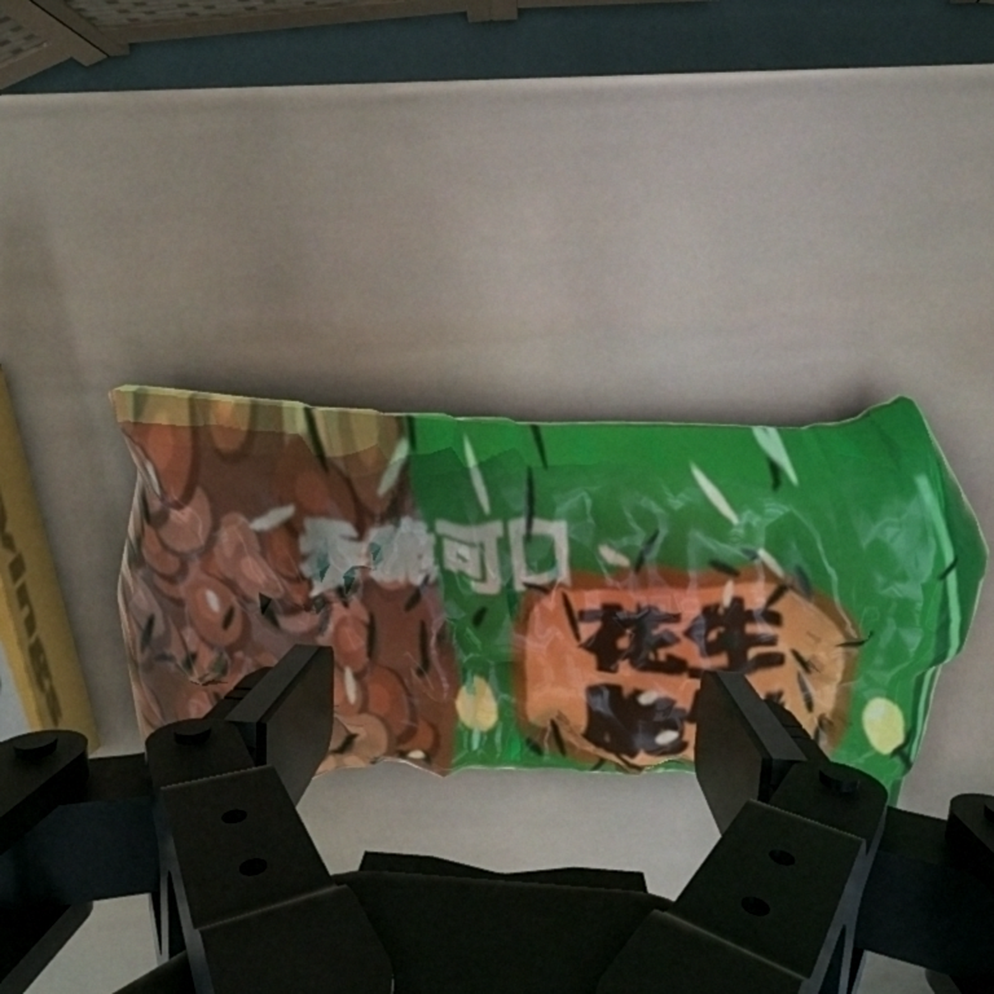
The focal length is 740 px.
Q: fingertips to pixel [449, 599], full move in tool frame pls
Answer in m.
A: left 0.016, then up 0.011, then forward 0.032
Q: fingertips to pixel [45, 295], full move in tool frame pls
Answer in m.
A: left 0.131, then up 0.087, then forward 0.063
Q: fingertips to pixel [619, 308], full move in tool frame pls
Answer in m.
A: right 0.026, then up 0.083, then forward 0.064
